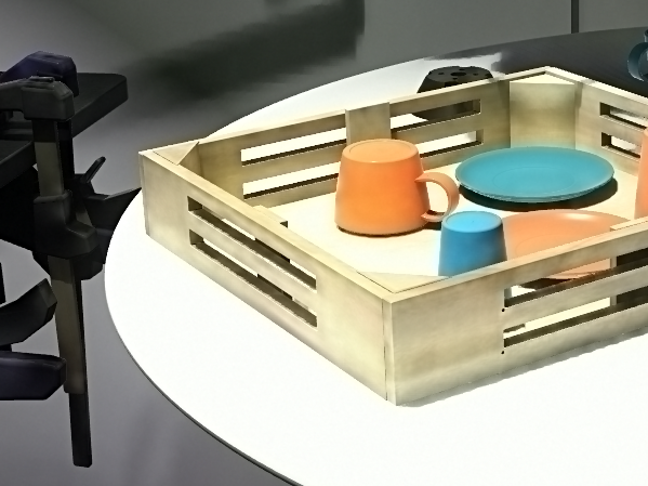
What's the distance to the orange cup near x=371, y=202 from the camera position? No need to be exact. 95 centimetres
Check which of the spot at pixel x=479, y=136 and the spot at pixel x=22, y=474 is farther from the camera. The spot at pixel x=22, y=474
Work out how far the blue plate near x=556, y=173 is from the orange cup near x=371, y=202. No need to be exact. 14 centimetres
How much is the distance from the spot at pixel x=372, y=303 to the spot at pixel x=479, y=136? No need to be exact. 36 centimetres
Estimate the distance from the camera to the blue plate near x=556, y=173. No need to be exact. 103 centimetres
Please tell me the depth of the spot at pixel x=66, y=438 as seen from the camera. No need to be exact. 233 centimetres
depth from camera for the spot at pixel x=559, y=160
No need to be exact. 106 centimetres
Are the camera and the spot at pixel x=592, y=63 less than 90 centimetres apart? No
